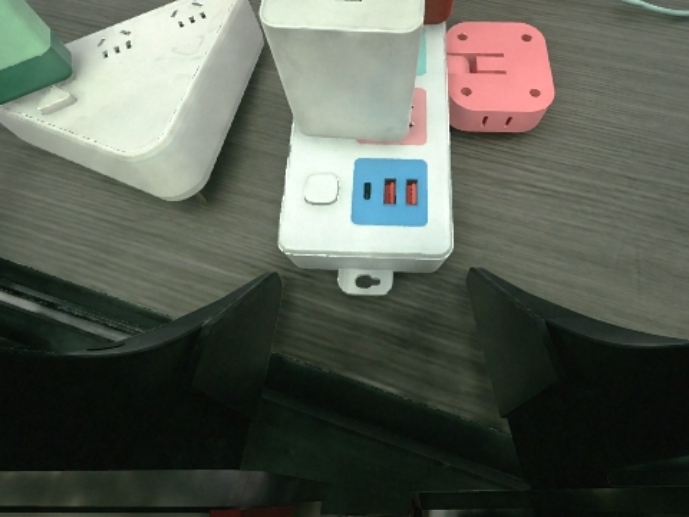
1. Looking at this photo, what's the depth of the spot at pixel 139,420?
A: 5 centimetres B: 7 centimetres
B: 7 centimetres
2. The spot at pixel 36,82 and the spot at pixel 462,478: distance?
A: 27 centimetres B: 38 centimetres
A: 27 centimetres
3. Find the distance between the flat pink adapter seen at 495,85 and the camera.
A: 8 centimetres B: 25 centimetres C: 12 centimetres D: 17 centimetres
D: 17 centimetres
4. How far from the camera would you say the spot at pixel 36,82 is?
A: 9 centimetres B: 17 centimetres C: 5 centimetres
B: 17 centimetres
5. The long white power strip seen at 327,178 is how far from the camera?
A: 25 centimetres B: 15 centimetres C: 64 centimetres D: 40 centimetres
B: 15 centimetres
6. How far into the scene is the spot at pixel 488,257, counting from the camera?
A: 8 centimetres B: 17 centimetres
B: 17 centimetres
